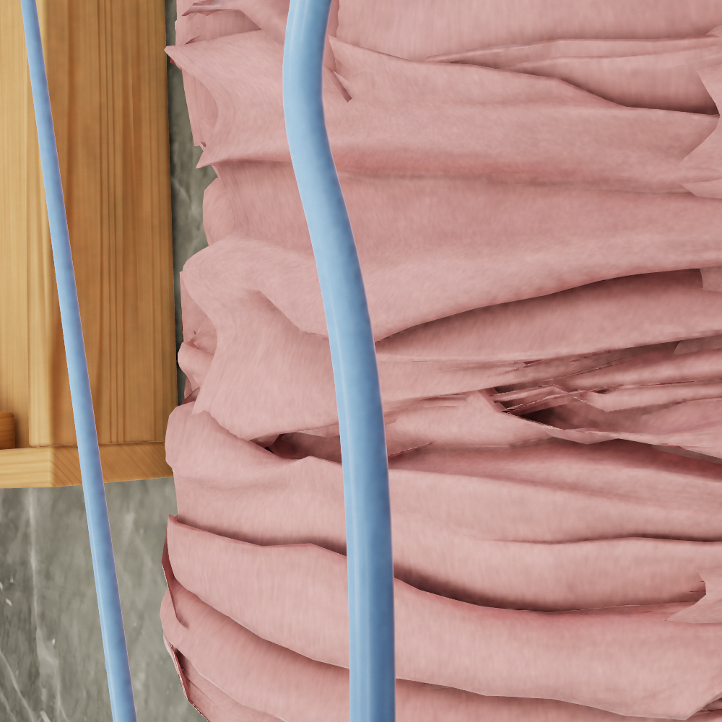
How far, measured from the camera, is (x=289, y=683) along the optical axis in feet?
0.771

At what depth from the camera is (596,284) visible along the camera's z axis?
204mm

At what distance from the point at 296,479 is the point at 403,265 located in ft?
0.226

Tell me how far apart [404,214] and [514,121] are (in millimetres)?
42

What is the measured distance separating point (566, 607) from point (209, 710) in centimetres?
12.6

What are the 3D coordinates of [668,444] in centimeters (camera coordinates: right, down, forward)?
(6.4, 1.7, 17.5)

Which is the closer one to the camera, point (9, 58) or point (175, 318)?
point (175, 318)

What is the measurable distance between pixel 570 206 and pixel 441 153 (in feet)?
0.128

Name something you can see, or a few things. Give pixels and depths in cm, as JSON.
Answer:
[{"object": "blue hanger", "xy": [354, 380], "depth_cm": 6.9}]

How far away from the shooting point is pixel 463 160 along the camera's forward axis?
218 millimetres

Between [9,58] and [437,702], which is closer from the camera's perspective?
[437,702]

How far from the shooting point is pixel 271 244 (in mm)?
247

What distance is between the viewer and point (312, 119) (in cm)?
7.6

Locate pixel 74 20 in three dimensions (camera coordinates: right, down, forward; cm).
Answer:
(-9.9, -11.8, 28.9)

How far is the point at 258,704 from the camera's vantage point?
239mm

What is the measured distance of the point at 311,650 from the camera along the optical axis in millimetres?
232

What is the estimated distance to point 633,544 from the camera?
182mm

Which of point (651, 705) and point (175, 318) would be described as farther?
point (175, 318)
